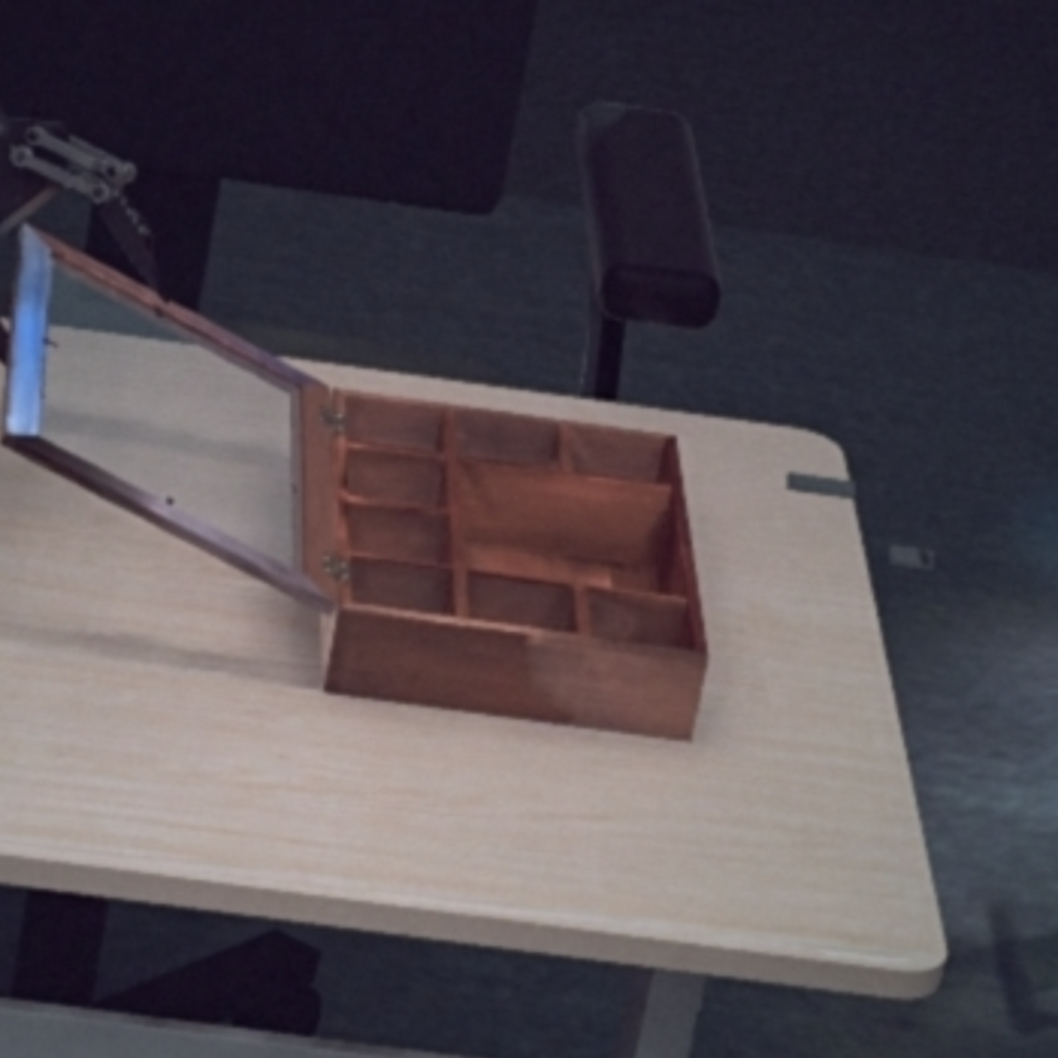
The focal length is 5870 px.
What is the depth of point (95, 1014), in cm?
316.1
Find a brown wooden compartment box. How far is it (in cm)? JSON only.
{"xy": [182, 442], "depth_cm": 306.1}
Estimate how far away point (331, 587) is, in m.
3.008
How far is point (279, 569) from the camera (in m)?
2.991
